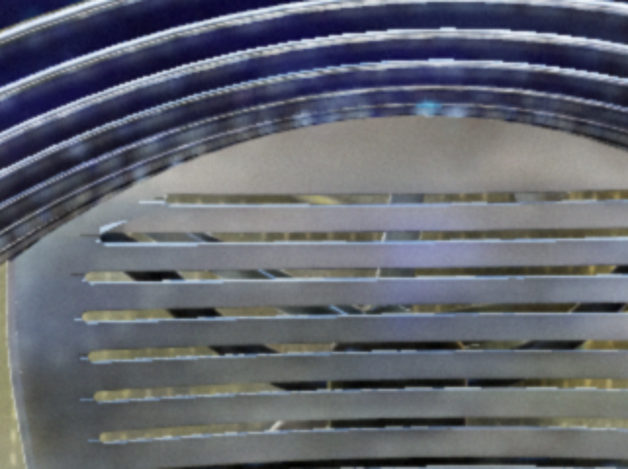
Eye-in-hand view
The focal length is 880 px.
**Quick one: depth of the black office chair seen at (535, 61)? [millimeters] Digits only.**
289

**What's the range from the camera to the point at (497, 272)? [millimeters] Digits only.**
1010

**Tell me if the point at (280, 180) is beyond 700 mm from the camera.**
no

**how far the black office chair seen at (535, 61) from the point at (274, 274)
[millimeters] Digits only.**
617

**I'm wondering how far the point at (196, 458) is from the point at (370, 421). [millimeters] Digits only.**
123

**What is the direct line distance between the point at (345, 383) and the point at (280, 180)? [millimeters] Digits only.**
156

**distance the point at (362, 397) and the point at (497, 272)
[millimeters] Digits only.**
471

